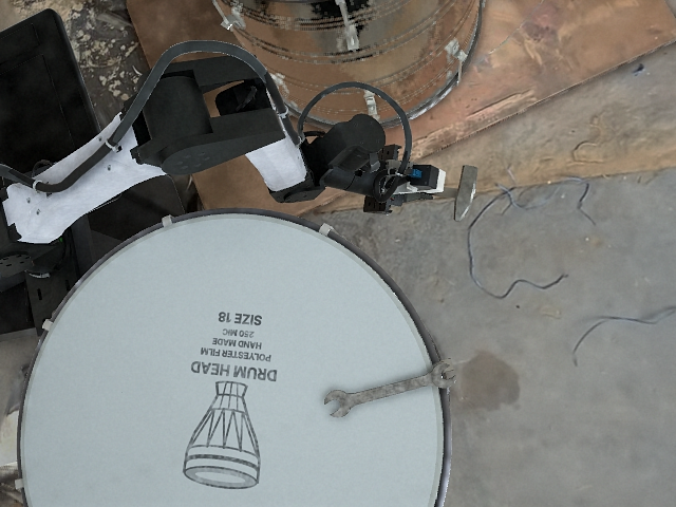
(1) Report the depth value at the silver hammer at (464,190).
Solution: About 96.2 cm.
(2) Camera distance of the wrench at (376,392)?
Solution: About 62.1 cm.
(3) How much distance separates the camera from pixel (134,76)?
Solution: About 125.4 cm.
